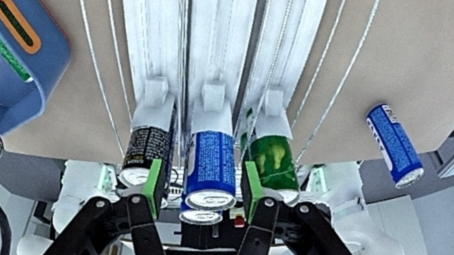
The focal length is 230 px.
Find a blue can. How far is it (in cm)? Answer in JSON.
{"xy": [201, 183], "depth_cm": 21.2}
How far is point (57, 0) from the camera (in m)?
0.22
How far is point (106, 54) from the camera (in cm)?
27.3
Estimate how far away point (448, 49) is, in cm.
20.4
